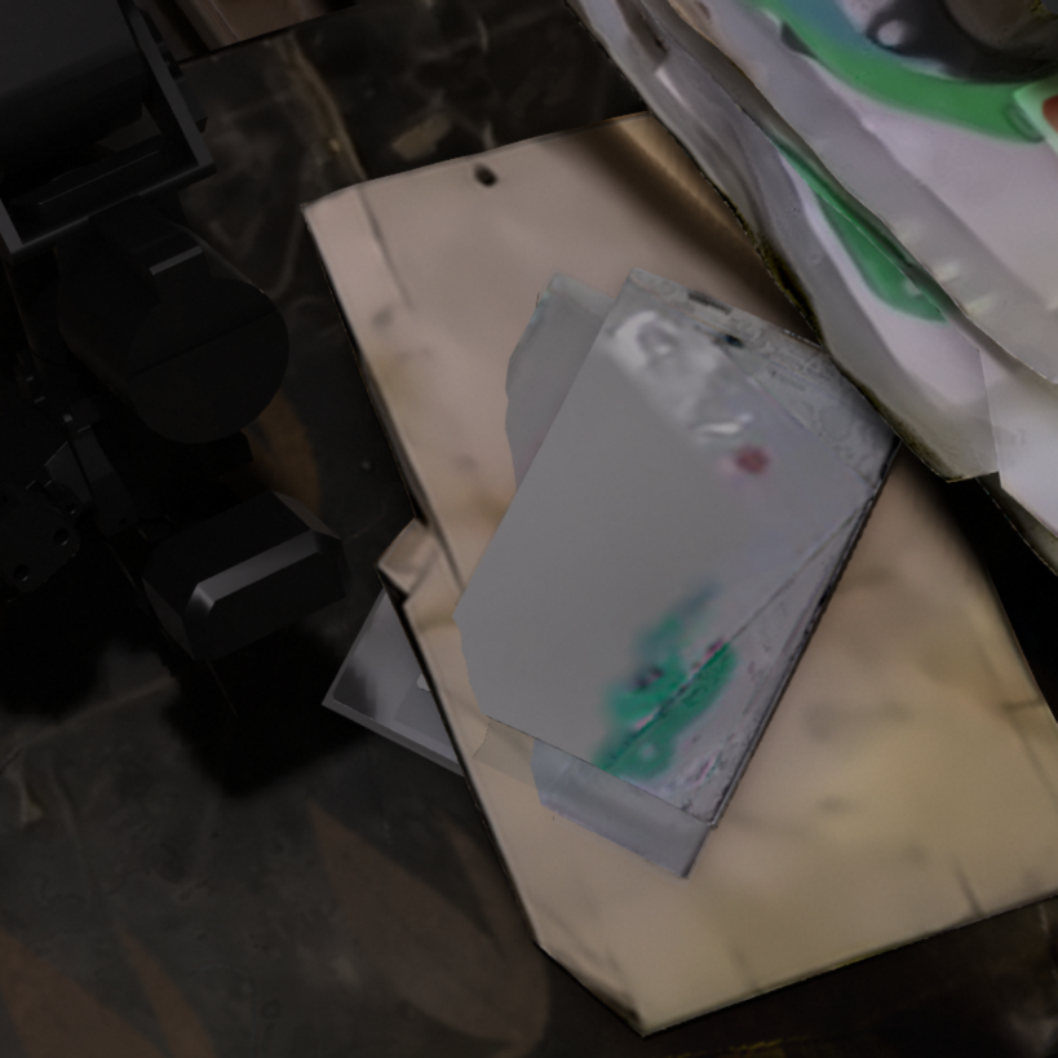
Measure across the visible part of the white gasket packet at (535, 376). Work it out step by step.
Actual size ~ 2.5 cm
Edge pixels: (509, 363), (566, 391)
Apparent size = sqrt((566 - 509)**2 + (391 - 363)**2) = 64 px
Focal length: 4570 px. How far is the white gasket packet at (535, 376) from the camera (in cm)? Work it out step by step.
Distance = focal length * actual size / apparent size = 4570 * 2.5 / 64 = 178.5 cm
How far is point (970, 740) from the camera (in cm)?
175.0
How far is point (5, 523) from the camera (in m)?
1.535
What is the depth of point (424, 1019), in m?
1.686
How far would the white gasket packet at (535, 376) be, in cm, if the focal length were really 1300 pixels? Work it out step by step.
Distance = focal length * actual size / apparent size = 1300 * 2.5 / 64 = 50.8 cm
